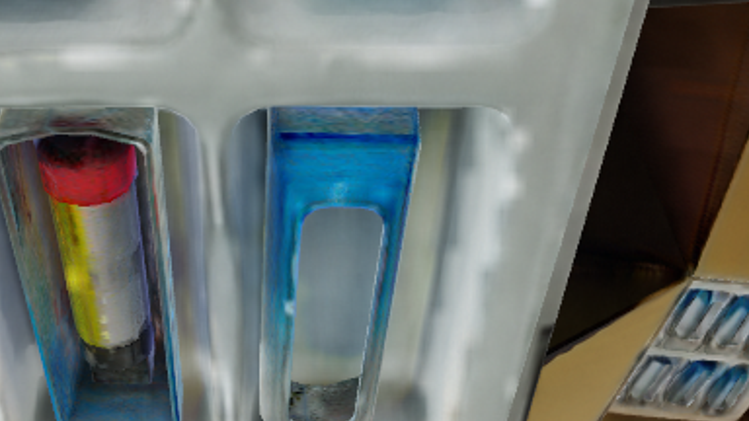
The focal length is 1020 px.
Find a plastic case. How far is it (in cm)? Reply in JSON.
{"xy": [387, 141], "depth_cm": 17.0}
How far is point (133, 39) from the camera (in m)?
0.149
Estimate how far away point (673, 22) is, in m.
0.996
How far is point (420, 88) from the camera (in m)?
0.153
